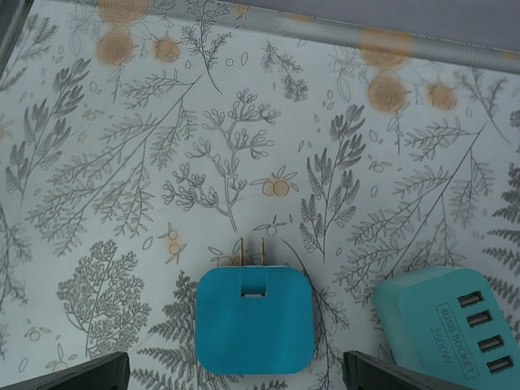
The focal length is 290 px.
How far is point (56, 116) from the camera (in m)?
0.20
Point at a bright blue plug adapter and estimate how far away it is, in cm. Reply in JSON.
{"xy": [223, 327], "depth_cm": 15.7}
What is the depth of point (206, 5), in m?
0.22
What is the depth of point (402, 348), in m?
0.15
